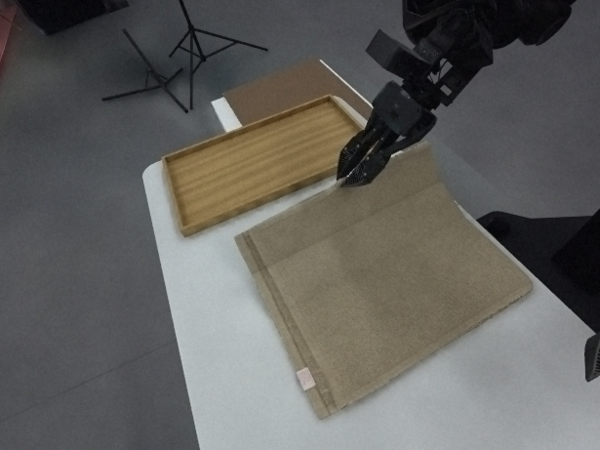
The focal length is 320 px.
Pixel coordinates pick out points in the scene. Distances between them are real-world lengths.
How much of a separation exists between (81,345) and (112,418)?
1.236 ft

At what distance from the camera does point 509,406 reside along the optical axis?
0.434m

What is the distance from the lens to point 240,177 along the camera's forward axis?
0.754m

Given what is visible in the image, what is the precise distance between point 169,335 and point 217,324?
985 mm

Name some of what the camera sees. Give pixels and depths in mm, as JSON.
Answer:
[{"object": "white box", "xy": [226, 119], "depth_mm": 2096}, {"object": "wooden tray wall", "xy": [181, 153], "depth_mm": 817}, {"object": "brown towel", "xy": [363, 319], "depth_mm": 517}]

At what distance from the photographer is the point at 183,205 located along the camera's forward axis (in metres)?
0.723

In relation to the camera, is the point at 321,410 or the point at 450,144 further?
the point at 450,144

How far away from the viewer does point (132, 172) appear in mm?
2064

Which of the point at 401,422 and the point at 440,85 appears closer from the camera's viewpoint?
the point at 401,422

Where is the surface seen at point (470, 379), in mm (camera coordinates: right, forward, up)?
(244, 458, -220)

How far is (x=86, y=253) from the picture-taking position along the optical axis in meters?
1.726

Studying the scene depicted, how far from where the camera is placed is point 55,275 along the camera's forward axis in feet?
5.475

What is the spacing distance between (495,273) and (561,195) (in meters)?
1.361

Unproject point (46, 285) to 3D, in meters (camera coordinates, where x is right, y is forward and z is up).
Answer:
(-1.288, 1.641, -0.306)

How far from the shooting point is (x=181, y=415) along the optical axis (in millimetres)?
1205

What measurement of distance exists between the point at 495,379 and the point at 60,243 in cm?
209.9

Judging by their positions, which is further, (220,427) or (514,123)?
(514,123)

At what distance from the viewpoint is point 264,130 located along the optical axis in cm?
84.7
